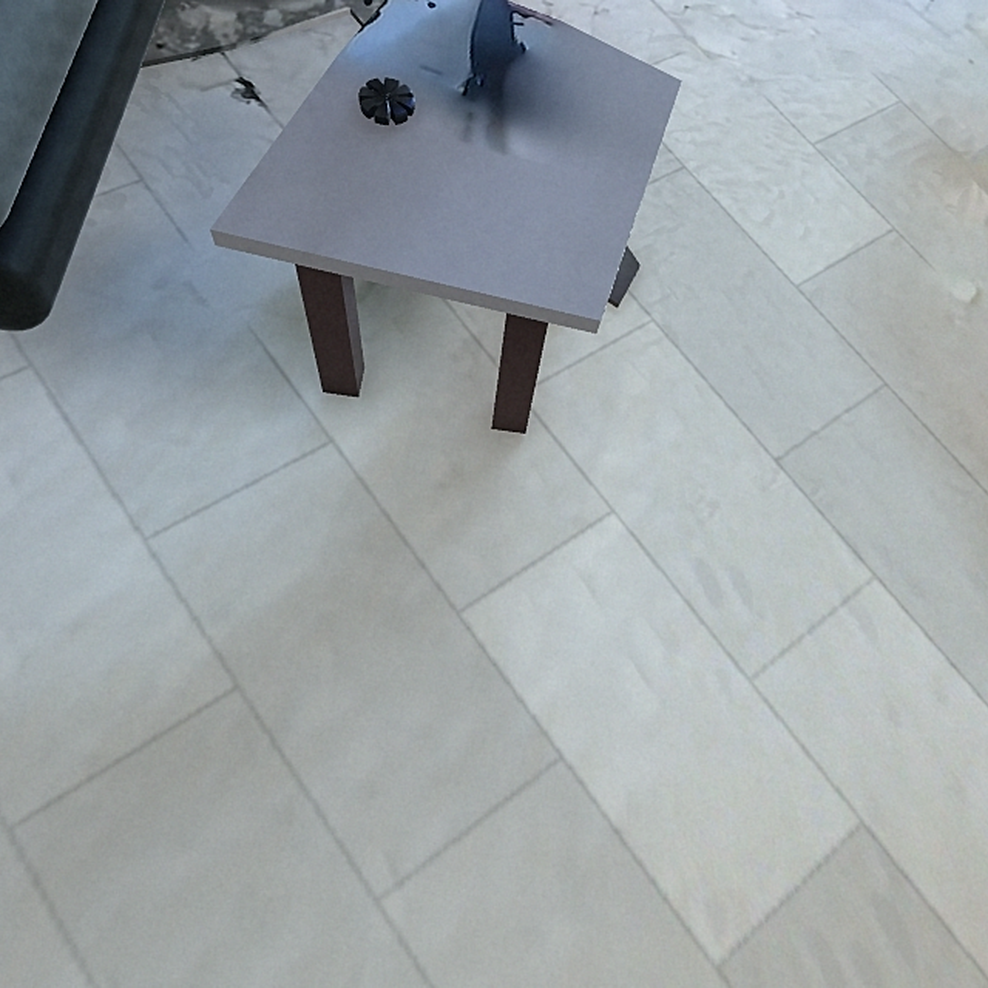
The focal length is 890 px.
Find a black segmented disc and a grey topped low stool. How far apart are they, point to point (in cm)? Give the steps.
Black segmented disc: at (392, 107), depth ≈ 55.7 cm
Grey topped low stool: at (511, 116), depth ≈ 58.3 cm
Difference across the image ≈ 7.1 cm
Depth difference = 58.3 - 55.7 = 2.6 cm
Total distance = sqrt(difference across the image^2 + depth difference^2) = sqrt(7.1^2 + 2.6^2) = 7.6 cm
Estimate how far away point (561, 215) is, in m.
0.558
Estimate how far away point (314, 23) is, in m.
0.878
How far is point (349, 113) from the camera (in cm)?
55.9
